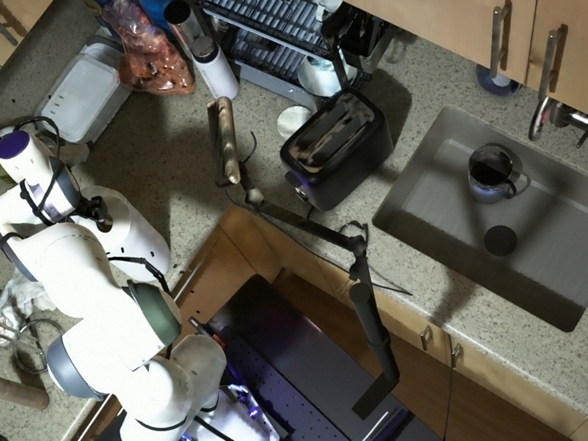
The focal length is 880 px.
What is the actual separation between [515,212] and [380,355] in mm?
789

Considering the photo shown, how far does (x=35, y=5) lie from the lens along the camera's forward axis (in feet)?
5.725

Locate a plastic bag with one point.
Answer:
(146, 42)

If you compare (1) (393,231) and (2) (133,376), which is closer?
(2) (133,376)

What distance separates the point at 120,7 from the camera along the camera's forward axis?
225.8 cm

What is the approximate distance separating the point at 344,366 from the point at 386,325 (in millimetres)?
699

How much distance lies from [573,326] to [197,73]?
1161mm

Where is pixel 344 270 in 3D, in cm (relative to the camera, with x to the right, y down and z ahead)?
(11.3, 11.2, 197.5)

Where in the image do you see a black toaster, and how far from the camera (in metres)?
(318, 154), 2.017 metres

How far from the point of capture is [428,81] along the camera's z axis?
2.224 m

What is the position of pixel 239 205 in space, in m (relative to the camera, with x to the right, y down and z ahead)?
(-0.108, -0.029, 1.757)

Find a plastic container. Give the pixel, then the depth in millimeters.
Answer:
(111, 104), 2353 millimeters

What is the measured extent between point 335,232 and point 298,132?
43.1cm

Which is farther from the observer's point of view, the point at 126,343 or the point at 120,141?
the point at 120,141

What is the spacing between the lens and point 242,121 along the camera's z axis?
2.278m

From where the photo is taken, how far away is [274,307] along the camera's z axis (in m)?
2.112

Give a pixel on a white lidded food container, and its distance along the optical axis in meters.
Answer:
[89, 97], 2.369 meters

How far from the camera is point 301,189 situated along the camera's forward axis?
2.108 m

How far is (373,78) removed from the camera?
225.3 centimetres

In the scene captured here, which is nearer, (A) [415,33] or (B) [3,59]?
(A) [415,33]

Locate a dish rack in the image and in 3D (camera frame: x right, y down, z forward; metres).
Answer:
(341, 9), at (0.100, -0.445, 1.867)

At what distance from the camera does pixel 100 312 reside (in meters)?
1.363
